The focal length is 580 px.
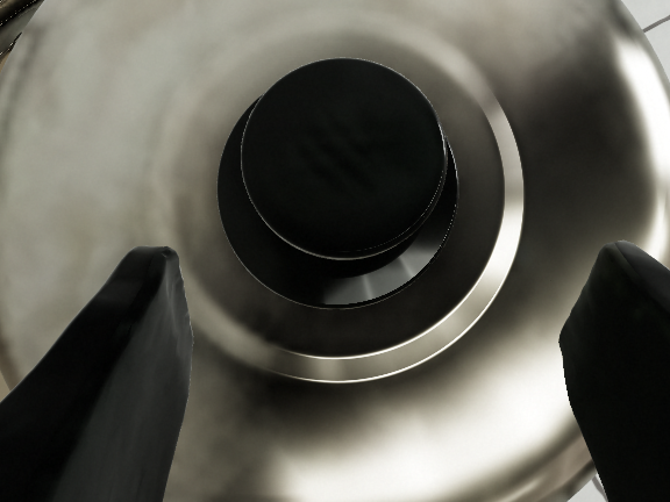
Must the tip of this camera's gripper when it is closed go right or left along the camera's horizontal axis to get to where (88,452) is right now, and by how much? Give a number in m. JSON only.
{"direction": "left", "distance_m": 0.029}

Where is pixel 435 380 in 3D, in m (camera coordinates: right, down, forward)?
(0.023, 0.029, 0.134)

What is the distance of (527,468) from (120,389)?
0.110 m

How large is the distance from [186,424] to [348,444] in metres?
0.037

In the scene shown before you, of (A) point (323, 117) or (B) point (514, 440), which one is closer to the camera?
(A) point (323, 117)

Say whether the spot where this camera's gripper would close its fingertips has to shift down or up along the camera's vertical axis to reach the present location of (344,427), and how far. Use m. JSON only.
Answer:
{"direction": "down", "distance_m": 0.034}

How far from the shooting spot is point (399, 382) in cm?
13.3

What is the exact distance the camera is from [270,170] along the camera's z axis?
0.331 feet

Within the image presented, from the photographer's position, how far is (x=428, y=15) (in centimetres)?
14.1

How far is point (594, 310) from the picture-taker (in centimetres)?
8.2

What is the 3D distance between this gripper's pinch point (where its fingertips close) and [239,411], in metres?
0.061

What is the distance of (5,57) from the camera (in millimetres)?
178

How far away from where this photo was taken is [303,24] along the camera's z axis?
0.449 feet

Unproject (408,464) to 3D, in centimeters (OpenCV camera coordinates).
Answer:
(1.7, 4.9, 13.5)

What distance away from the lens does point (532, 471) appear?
140 millimetres

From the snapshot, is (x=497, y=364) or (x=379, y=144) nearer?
(x=379, y=144)

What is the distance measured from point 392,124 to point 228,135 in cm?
4.7

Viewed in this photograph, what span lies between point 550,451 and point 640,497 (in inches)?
2.75

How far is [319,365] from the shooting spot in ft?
0.430

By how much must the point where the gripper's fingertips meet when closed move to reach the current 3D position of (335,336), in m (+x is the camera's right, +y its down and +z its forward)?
(-0.007, 0.013, 0.042)

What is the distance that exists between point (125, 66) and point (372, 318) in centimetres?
8.4

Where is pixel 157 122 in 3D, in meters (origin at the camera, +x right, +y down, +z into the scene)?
(-0.042, -0.030, 0.136)

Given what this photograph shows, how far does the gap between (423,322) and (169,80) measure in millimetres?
82

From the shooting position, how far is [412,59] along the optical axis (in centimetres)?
13.6
